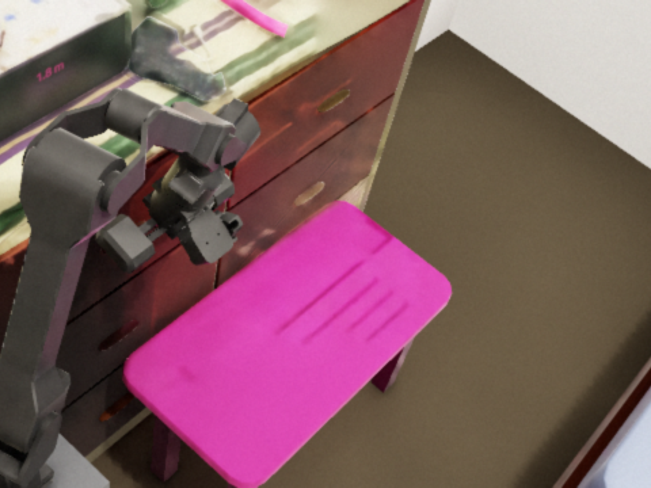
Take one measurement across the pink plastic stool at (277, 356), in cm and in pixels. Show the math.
Real size ≈ 60.5 cm
Endpoints: (152, 453), (414, 252)
Apparent size = √((414 - 152)² + (453 - 252)²) = 330 px
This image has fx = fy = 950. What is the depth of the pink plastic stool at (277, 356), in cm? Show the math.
Depth = focal length · real size / apparent size = 950 · 60.5 / 330 = 174.2 cm
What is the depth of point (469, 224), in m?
2.37
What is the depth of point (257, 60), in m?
1.34
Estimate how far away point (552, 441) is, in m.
2.03
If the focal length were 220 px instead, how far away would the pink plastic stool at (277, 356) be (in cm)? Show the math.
Depth = focal length · real size / apparent size = 220 · 60.5 / 330 = 40.3 cm
